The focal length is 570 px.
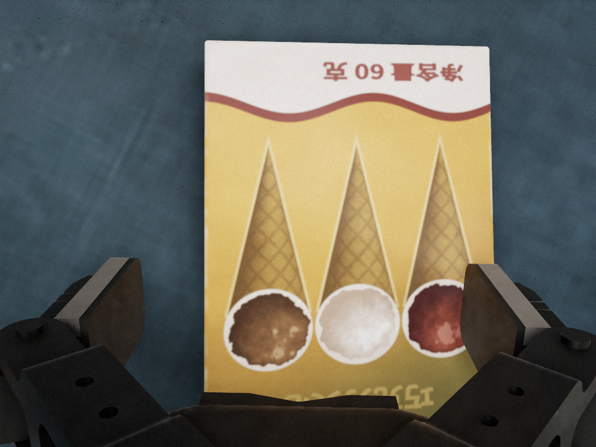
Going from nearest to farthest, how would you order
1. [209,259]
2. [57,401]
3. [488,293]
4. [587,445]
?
[57,401]
[587,445]
[488,293]
[209,259]

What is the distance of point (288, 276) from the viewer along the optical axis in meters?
0.163

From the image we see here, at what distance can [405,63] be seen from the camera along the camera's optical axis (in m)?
0.168

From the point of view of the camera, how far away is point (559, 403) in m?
0.078

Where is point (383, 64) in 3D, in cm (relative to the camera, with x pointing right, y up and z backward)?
(2.5, 4.7, -16.8)

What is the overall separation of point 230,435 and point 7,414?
49 millimetres

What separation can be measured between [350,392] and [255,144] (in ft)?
0.251

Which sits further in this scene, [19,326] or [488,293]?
[488,293]

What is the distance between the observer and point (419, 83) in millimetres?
169

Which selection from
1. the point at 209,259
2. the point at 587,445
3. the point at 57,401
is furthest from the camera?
the point at 209,259

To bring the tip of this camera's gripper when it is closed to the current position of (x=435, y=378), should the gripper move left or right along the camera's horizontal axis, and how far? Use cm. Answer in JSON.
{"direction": "right", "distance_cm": 3.9}

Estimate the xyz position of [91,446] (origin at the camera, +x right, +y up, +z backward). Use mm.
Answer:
(-25, -27, -68)

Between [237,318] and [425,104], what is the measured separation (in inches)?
3.29

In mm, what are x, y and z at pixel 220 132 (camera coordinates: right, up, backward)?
(-22, 26, -162)

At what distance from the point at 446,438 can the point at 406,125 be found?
0.379ft

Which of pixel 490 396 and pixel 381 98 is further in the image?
pixel 381 98

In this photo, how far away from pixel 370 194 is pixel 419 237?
0.019 m

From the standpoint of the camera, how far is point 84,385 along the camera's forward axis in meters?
0.083

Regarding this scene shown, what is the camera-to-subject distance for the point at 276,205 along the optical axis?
0.163 metres

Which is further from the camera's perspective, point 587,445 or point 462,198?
point 462,198

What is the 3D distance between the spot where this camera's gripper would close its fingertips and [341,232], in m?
0.021

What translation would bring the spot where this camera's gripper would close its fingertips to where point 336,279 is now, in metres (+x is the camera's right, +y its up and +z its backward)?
(0.010, 0.001, -0.009)

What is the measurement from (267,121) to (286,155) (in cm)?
1.1

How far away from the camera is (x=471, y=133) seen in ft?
0.558

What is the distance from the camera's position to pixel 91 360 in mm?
87

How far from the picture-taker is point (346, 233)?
0.165 m

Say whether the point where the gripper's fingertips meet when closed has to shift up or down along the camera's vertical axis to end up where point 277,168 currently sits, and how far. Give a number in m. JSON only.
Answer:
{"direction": "up", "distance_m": 0.033}
